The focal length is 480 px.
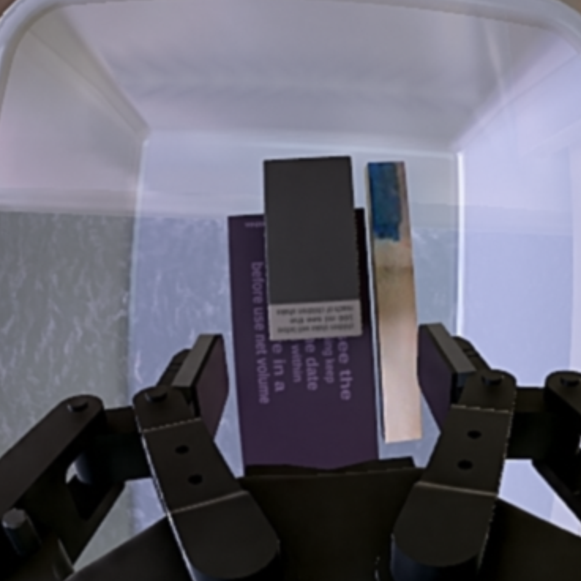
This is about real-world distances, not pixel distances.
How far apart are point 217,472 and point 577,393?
0.077 metres

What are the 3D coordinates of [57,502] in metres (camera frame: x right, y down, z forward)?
(-0.047, 0.043, 0.082)

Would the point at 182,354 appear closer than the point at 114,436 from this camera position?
No

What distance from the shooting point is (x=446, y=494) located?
0.061 metres

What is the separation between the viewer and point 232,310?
0.708 ft

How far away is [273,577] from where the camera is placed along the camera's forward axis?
0.054 metres

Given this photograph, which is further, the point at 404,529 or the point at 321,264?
the point at 321,264

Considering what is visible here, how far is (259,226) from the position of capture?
21.5 cm

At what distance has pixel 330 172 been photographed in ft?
0.615

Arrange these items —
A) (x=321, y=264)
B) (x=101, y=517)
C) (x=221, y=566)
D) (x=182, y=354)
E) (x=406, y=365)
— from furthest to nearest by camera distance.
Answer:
1. (x=406, y=365)
2. (x=321, y=264)
3. (x=182, y=354)
4. (x=101, y=517)
5. (x=221, y=566)

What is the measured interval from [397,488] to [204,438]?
0.114ft

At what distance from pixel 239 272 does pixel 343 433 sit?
88 millimetres

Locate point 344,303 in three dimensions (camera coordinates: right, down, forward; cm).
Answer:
(2.1, 0.5, 18.8)

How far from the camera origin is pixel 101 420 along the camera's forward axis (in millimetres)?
103

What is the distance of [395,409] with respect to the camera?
0.215m

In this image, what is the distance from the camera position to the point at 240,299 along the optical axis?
0.216m
